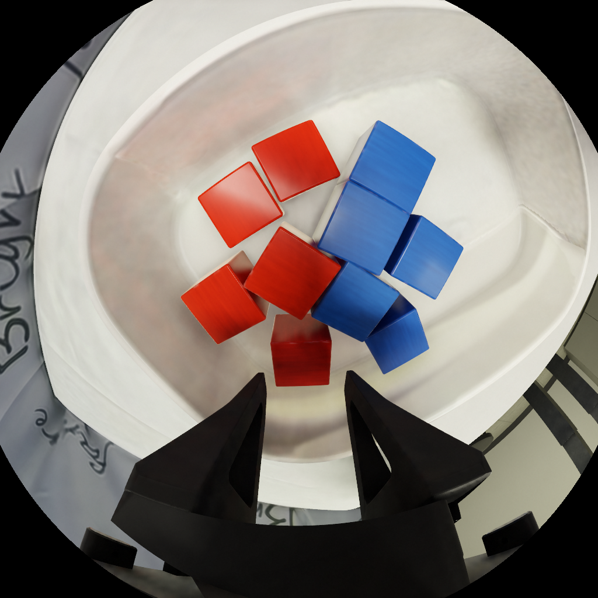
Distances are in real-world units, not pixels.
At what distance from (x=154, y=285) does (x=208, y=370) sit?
0.172ft

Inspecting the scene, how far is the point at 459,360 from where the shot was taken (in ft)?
0.356

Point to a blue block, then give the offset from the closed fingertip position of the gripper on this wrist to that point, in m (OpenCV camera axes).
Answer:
(383, 162), offset (0.031, -0.096, -0.030)

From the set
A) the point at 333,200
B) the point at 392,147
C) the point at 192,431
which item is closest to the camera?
the point at 192,431

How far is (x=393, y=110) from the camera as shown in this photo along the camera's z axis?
9.0 centimetres

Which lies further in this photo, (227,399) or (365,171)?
(227,399)

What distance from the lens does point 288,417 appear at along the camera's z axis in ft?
0.430

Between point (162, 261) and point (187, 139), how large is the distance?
0.066m

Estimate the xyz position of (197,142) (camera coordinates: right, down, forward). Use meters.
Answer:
(-0.042, -0.065, 0.073)

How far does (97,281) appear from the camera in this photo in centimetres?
6.7

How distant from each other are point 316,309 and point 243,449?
71 mm

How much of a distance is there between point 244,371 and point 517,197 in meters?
0.235

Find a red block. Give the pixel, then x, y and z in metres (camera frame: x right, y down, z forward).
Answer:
(291, 289), at (-0.003, -0.004, 0.100)

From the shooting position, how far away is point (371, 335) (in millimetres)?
110

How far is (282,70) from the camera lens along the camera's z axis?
5.4 centimetres

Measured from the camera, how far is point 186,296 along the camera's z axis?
0.100 meters

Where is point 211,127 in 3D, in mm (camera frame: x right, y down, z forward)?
(-35, -69, 69)

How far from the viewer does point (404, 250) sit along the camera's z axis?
0.305ft

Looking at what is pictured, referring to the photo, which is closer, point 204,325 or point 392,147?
point 392,147
